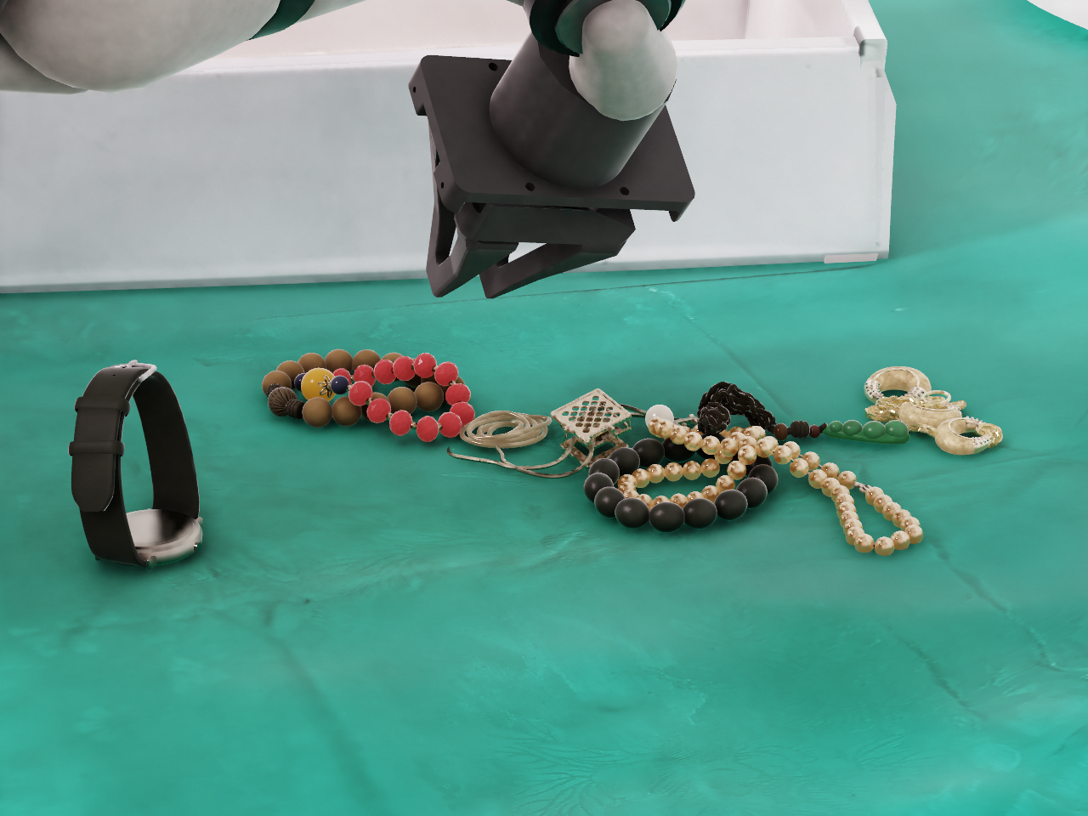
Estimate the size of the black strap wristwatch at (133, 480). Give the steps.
True size: about 7.5 cm
Edge pixels: (110, 366), (151, 568)
Size in the image = sqrt((151 - 110)^2 + (568 - 366)^2) = 206 px
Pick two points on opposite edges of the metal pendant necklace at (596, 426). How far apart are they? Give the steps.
True size: about 2.9 cm
Edge pixels: (560, 444), (627, 411)
Size in the image = sqrt((627 - 560)^2 + (444 - 411)^2) = 75 px
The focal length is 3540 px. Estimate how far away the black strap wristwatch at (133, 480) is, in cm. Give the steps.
Depth = focal length * true size / size in the image = 3540 * 7.5 / 206 = 128.9 cm
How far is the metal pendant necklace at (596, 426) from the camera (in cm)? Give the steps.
Depth = focal length * true size / size in the image = 3540 * 2.9 / 75 = 136.9 cm
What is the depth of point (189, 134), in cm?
152.7
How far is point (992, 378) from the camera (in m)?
1.451
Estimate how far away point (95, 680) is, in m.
1.218
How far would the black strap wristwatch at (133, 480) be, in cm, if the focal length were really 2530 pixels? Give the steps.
Depth = focal length * true size / size in the image = 2530 * 7.5 / 206 = 92.1 cm
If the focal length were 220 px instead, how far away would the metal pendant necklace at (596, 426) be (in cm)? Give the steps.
Depth = focal length * true size / size in the image = 220 * 2.9 / 75 = 8.5 cm
